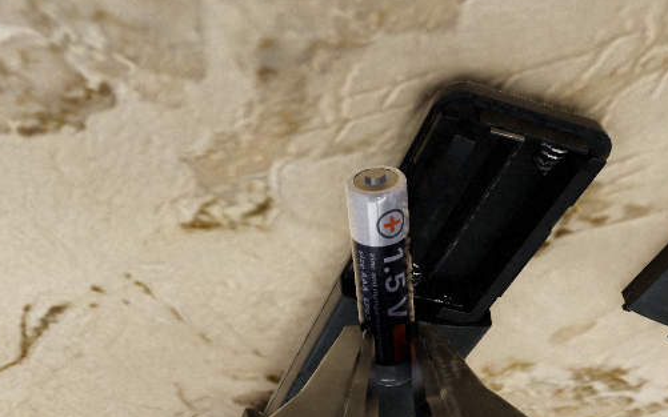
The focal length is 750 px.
depth at pixel <262, 377>: 21.4 centimetres.
depth at pixel <186, 179>: 16.1 centimetres.
depth at pixel <511, 248>: 15.9 centimetres.
